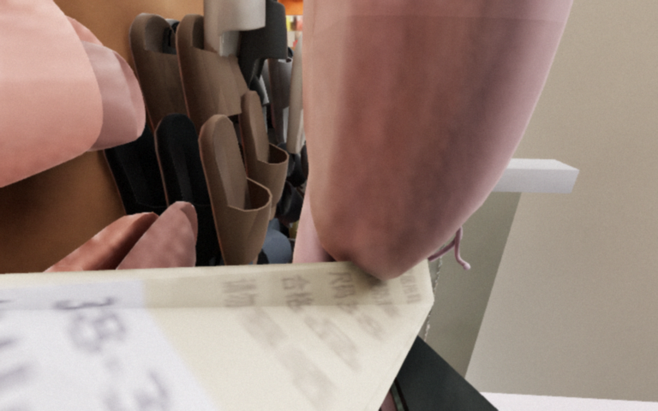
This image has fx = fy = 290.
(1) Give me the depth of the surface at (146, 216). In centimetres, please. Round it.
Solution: 22 centimetres
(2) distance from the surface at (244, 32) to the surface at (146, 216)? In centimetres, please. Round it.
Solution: 38 centimetres
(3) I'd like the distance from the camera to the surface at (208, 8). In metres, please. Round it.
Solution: 0.39 metres
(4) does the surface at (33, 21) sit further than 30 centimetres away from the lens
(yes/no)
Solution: No
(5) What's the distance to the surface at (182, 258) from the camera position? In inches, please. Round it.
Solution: 8 inches
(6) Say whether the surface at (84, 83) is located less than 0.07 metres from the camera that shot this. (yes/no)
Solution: No
